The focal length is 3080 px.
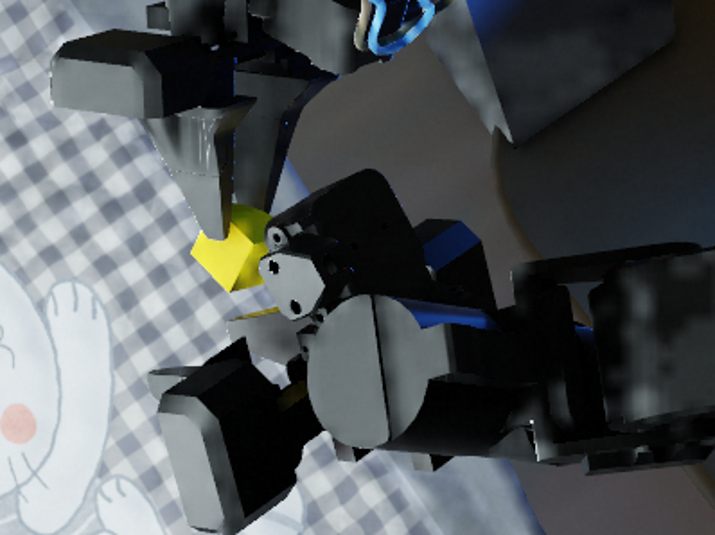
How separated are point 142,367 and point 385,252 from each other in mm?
339

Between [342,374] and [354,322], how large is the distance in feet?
0.065

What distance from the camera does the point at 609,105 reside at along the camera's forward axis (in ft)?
7.235

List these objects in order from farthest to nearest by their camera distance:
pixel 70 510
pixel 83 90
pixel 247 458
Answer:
pixel 70 510, pixel 83 90, pixel 247 458

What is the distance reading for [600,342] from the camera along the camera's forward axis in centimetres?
116.2

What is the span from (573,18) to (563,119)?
0.624 ft

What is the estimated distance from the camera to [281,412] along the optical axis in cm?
123.5

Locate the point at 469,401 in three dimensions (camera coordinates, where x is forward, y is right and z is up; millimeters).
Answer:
(1137, 41, -49)

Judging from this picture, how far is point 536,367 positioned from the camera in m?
1.153

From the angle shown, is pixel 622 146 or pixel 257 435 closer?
pixel 257 435

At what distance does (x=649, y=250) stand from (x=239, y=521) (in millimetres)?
197

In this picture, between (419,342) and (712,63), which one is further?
(712,63)

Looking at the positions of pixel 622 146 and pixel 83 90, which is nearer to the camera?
pixel 83 90

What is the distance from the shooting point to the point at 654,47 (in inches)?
86.52

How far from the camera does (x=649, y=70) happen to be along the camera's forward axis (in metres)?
2.206

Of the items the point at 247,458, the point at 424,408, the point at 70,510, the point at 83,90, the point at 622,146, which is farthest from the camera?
the point at 622,146

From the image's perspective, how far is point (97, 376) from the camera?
61.04 inches

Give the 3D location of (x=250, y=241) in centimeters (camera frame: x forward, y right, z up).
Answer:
(136.9, -4.8, 1.2)

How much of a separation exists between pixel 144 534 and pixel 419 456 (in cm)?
33.1

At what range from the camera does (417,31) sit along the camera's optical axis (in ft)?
4.161

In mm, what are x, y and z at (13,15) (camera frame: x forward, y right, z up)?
(1597, -179, 131)

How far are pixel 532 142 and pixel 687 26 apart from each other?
0.455 feet

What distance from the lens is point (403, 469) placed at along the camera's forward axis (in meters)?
1.521
